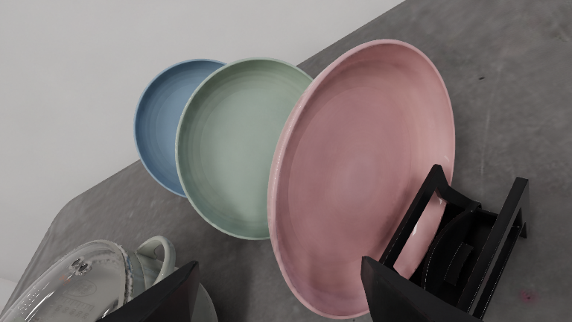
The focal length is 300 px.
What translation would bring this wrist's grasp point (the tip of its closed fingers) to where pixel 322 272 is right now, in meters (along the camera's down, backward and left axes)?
(0.039, -0.103, -0.029)

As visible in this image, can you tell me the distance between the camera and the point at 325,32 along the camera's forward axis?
0.601m

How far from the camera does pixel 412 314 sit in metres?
0.083

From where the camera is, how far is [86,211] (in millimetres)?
756

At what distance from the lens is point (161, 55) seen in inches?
23.84

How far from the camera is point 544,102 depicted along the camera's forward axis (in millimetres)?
310

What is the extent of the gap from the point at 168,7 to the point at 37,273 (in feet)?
2.171

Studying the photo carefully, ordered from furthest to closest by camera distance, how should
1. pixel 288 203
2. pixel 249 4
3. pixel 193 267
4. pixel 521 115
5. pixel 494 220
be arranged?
pixel 249 4 > pixel 521 115 > pixel 494 220 > pixel 288 203 > pixel 193 267

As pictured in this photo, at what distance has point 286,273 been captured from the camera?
0.169 meters

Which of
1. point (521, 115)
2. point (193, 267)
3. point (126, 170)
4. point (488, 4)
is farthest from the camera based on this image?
point (126, 170)

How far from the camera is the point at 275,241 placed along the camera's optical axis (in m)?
0.161

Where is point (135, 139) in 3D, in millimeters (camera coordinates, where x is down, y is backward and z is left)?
(-28, -377, 190)

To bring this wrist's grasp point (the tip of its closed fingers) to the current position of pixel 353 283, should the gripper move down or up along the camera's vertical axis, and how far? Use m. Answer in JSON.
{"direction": "down", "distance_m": 0.054}

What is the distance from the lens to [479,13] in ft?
1.446

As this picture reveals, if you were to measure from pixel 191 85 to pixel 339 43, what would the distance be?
32.3 centimetres

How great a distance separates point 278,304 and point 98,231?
1.701 ft

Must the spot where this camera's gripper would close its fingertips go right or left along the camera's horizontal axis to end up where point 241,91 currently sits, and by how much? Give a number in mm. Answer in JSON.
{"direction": "left", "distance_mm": 47}

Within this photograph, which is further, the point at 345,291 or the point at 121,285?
the point at 121,285

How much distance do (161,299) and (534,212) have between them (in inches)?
11.86

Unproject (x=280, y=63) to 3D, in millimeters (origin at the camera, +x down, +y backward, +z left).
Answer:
(-106, -325, 6)

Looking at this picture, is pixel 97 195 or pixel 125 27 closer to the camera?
pixel 125 27

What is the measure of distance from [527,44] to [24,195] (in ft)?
3.788

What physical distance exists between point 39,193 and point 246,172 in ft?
2.684

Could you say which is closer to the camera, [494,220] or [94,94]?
[494,220]

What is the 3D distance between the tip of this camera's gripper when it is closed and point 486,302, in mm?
175

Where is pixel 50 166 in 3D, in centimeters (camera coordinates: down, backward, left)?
(1.4, -77.6, 61.1)

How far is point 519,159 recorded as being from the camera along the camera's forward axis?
11.37 inches
